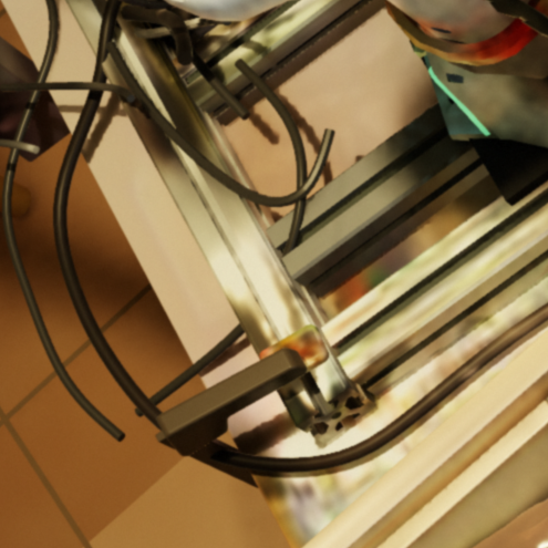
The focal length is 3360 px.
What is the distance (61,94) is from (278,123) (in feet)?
0.545

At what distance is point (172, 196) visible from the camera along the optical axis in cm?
205.8

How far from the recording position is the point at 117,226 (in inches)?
122.14

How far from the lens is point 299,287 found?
2009 mm

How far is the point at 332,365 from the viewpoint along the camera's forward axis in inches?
77.40

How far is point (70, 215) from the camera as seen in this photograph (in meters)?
3.133

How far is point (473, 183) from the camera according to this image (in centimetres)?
200.3

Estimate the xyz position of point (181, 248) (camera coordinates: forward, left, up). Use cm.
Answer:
(209.3, 5.8, 1.6)

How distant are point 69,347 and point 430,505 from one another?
126.0 cm

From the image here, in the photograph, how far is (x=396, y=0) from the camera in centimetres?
177.2

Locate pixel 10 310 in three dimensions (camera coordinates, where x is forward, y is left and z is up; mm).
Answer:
(3129, 246, -34)

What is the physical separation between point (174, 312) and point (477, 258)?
228 millimetres

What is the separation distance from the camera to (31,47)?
2197 millimetres

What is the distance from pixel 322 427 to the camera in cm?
199.0

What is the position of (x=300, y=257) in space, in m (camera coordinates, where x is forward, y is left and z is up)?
(2.001, -0.016, 0.010)

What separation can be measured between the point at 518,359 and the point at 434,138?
0.205 metres

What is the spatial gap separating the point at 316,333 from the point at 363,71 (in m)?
0.189

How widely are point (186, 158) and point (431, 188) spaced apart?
0.172 meters
